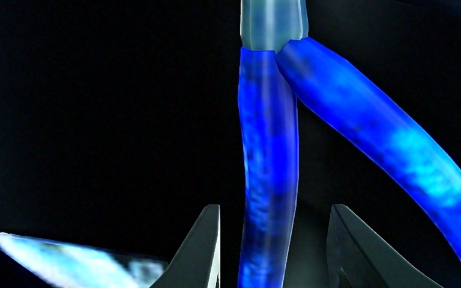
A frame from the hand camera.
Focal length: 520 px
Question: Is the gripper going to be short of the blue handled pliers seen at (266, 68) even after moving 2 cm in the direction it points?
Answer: No

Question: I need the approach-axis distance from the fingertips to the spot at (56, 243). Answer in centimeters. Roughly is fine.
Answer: Around 2 cm

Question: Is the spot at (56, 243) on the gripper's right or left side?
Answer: Left

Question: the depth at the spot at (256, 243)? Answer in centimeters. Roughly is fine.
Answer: Around 13 cm

